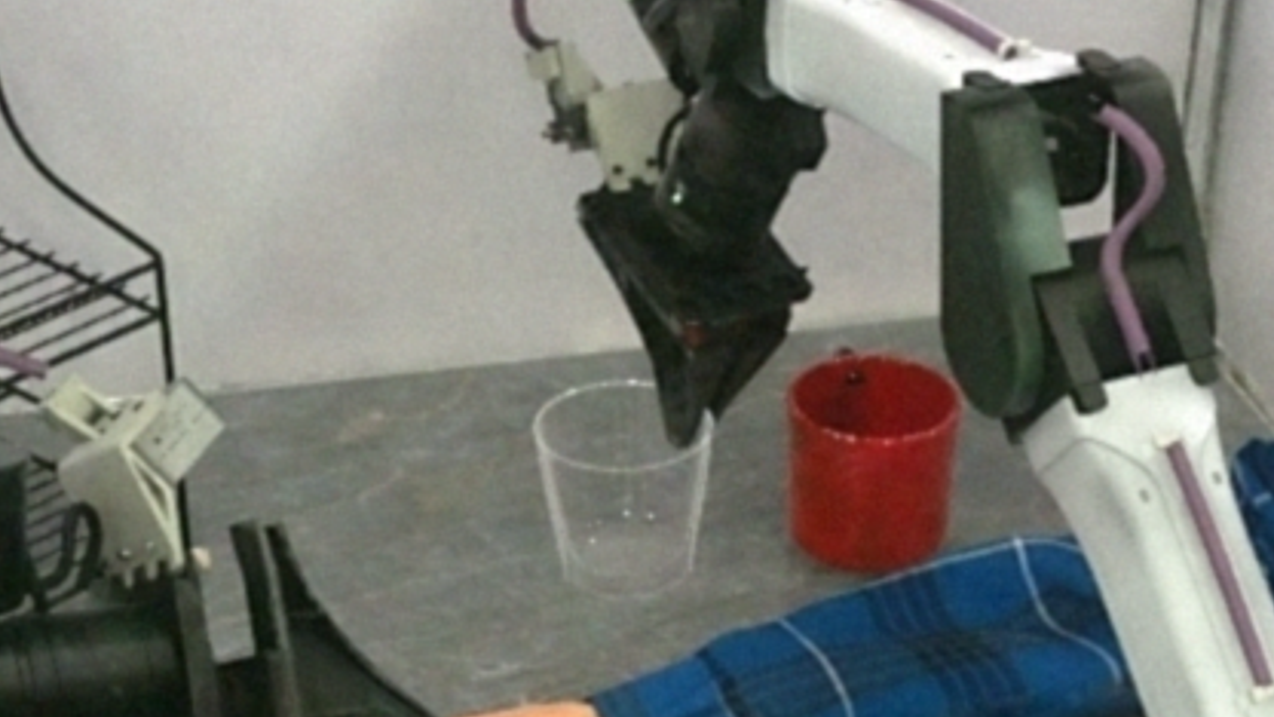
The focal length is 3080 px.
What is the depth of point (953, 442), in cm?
155.8
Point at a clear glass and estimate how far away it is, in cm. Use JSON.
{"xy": [656, 494], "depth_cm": 147.8}
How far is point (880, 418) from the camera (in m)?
1.611
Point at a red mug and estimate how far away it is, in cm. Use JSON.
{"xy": [880, 455], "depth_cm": 152.6}
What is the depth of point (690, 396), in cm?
149.0
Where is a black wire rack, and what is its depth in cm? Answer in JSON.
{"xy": [56, 182], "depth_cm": 147.6}
